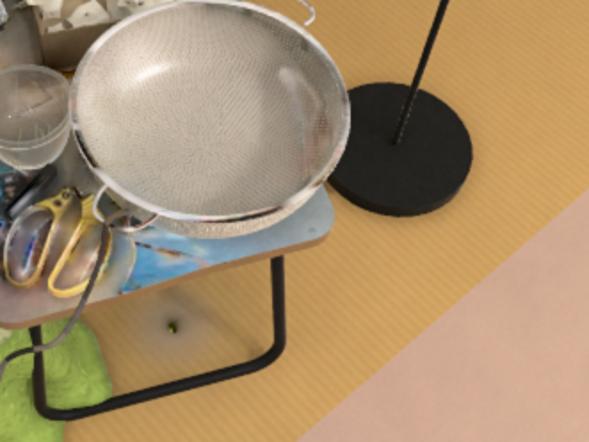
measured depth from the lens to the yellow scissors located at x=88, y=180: 112.5 cm
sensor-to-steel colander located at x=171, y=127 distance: 117.1 cm
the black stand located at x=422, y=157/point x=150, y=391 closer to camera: Point x=150, y=391
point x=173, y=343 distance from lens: 139.0 cm
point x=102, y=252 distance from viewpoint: 98.5 cm
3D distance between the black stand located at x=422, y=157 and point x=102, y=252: 68.3 cm
